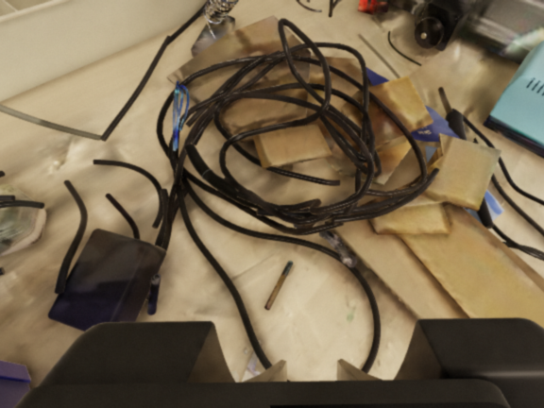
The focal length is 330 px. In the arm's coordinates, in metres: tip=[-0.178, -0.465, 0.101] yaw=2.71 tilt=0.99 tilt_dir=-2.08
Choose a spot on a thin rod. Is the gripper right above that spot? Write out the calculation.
Thin rod: pixel (275, 294)
Where the gripper would land: (294, 384)
Offset right in the image: about -0.018 m
Offset up in the image: about 0.067 m
Image right, in the arm's axes = (cos(yaw), sin(yaw)) = (cos(2.71), sin(2.71)) = (-0.908, 0.418)
Image up, in the arm's axes = (-sin(yaw), cos(yaw)) = (-0.418, -0.908)
Move = offset right * image right + offset up * image up = -0.018 * (-0.908, 0.418) + 0.067 * (-0.418, -0.908) = (-0.012, -0.068) m
New position = tip + move = (-0.178, -0.465) + (-0.012, -0.068) = (-0.190, -0.533) m
Distance to move = sqrt((-0.012)^2 + (-0.068)^2) = 0.069 m
Lined up (within 0.02 m)? 0.069 >= 0.02, so no
